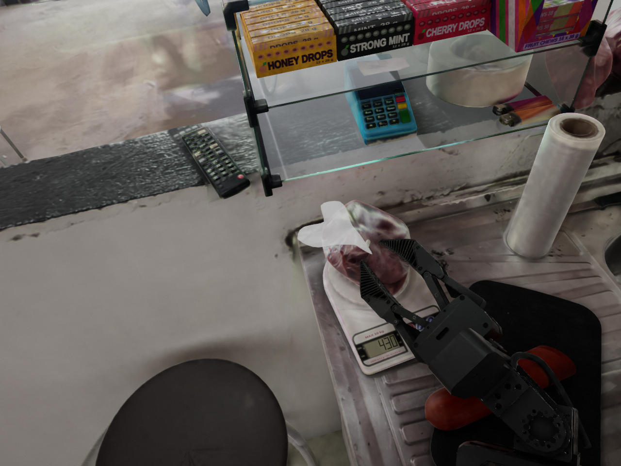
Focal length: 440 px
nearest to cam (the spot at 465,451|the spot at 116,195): the spot at 465,451
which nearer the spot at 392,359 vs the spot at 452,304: the spot at 452,304
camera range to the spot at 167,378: 85 cm
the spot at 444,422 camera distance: 50 cm
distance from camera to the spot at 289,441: 120 cm
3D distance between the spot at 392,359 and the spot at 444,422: 10 cm
